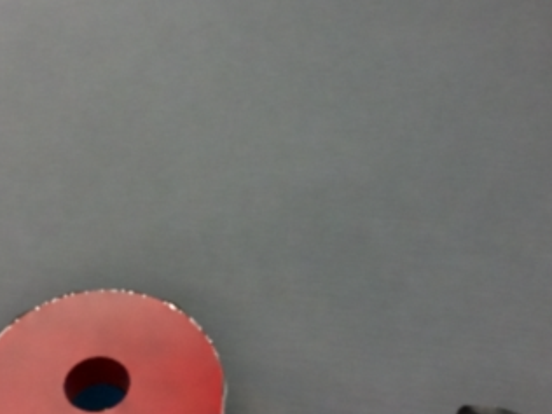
The spot at pixel x=109, y=67 — depth? ~266mm
Give me the range from the camera to the spot at pixel x=294, y=255. ~206mm
What's the extra depth of the spot at pixel x=374, y=114 beyond the spot at pixel x=516, y=271? ~47mm
Taking depth into account, what's the distance between the spot at pixel x=516, y=271 and the spot at pixel x=109, y=67? ~144mm
Which lies at the greater depth: the spot at pixel x=133, y=110 or the spot at pixel x=418, y=278? the spot at pixel x=133, y=110
Estimate the distance between the camera and the spot at pixel x=240, y=123. ~247mm
